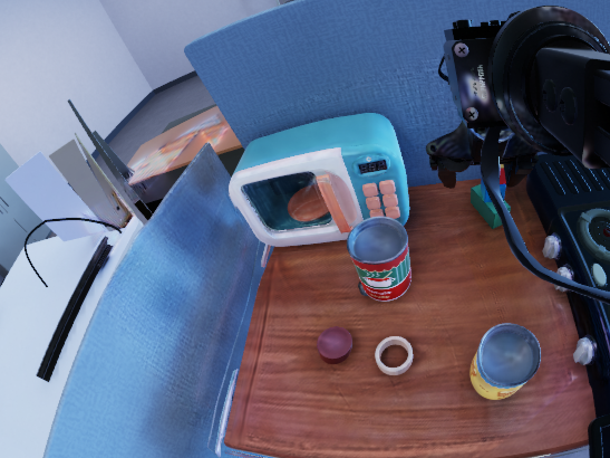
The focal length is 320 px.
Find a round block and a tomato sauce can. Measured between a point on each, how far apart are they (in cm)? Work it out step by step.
Round block: pixel (339, 340), depth ≈ 35.4 cm
Tomato sauce can: pixel (384, 266), depth ≈ 32.9 cm
Offset in the image plane ≈ 9.6 cm
Depth offset = 35.4 - 32.9 = 2.5 cm
Straight-line distance = √(offset in the image plane² + depth offset²) = √(9.6² + 2.5²) = 9.9 cm
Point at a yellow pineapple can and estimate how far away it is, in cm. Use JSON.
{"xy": [501, 356], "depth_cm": 24.5}
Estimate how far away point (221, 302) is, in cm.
59.7
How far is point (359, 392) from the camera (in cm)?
32.0
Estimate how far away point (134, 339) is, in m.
0.427
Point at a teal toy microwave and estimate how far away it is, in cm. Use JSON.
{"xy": [345, 152], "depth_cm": 34.8}
